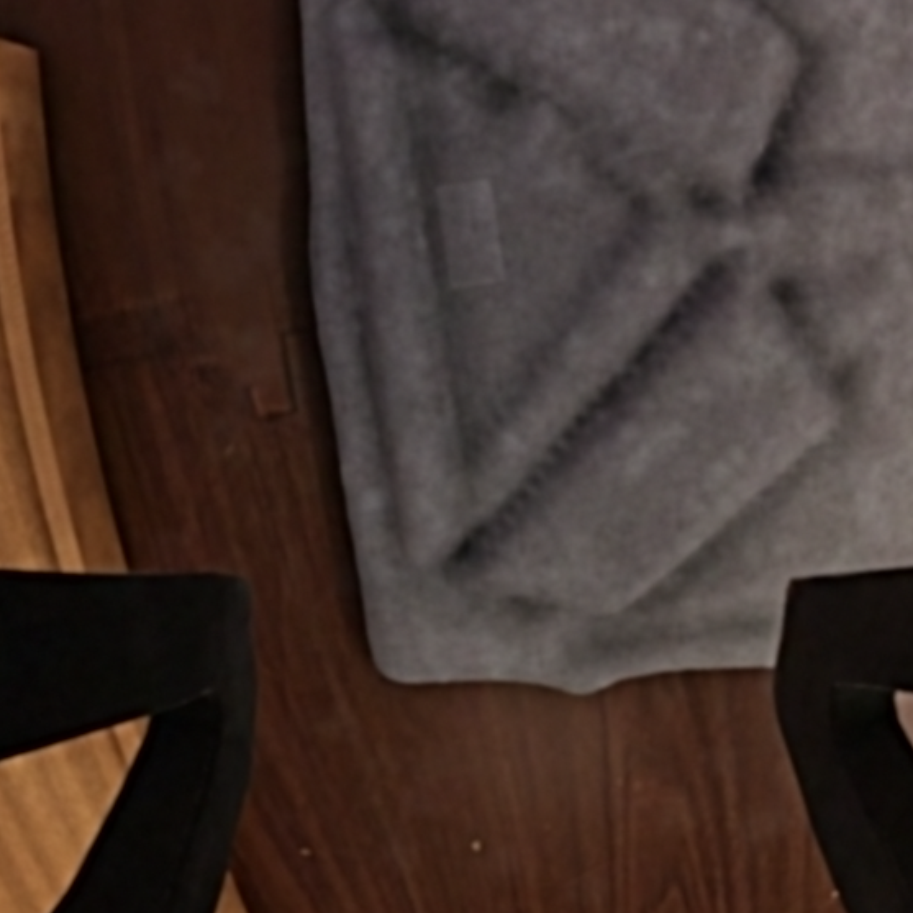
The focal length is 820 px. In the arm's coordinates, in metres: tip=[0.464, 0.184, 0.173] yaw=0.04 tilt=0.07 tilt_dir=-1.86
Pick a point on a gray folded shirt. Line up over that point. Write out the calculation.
Gray folded shirt: at (792, 287)
Spot straight below the gripper: (506, 383)
Offset right in the picture ≈ 0.075 m
Offset up in the picture ≈ 0.026 m
Picture right, in the arm's axes = (cos(yaw), sin(yaw)) = (cos(0.04), sin(0.04)) = (0.999, 0.040)
Picture up, in the arm's axes = (-sin(yaw), cos(yaw)) = (-0.040, 0.999)
Move = offset right × picture right + offset up × picture up = 0.075 × (0.999, 0.040) + 0.026 × (-0.040, 0.999) = (0.074, 0.029) m
Goal = tip + move = (0.464, 0.184) + (0.074, 0.029) = (0.538, 0.213) m
Length of the move = √(0.074² + 0.029²) = 0.079 m
Lined up already (within 0.02 m)? 0.079 ≥ 0.02, so no
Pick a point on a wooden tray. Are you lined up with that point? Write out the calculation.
Wooden tray: at (41, 323)
Spot straight below the gripper: (506, 383)
Offset right in the picture ≈ -0.130 m
Offset up in the picture ≈ 0.016 m
Picture right, in the arm's axes = (cos(yaw), sin(yaw)) = (cos(0.04), sin(0.04)) = (0.999, 0.040)
Picture up, in the arm's axes = (-sin(yaw), cos(yaw)) = (-0.040, 0.999)
Move = offset right × picture right + offset up × picture up = -0.130 × (0.999, 0.040) + 0.016 × (-0.040, 0.999) = (-0.131, 0.011) m
Goal = tip + move = (0.464, 0.184) + (-0.131, 0.011) = (0.333, 0.195) m
Length of the move = √((-0.131)² + 0.011²) = 0.131 m
Lined up (within 0.02 m)? 0.131 ≥ 0.02, so no
